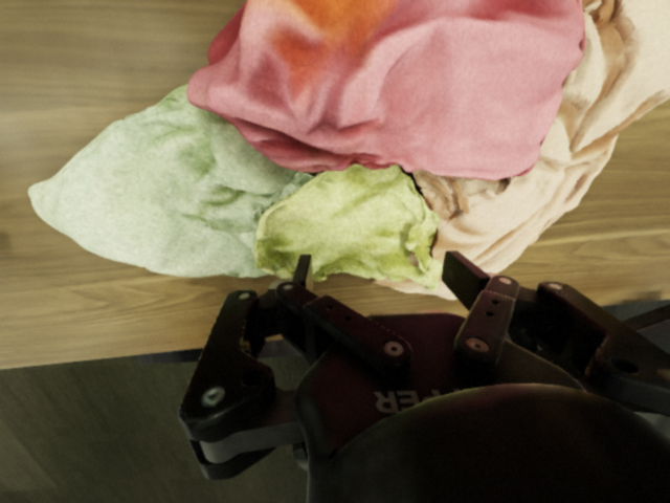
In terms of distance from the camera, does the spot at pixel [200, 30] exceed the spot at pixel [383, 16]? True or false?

True

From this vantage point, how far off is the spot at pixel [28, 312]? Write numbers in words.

Thirty centimetres

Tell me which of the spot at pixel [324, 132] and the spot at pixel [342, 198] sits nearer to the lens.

The spot at pixel [324, 132]

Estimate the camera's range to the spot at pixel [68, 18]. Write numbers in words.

Twenty centimetres

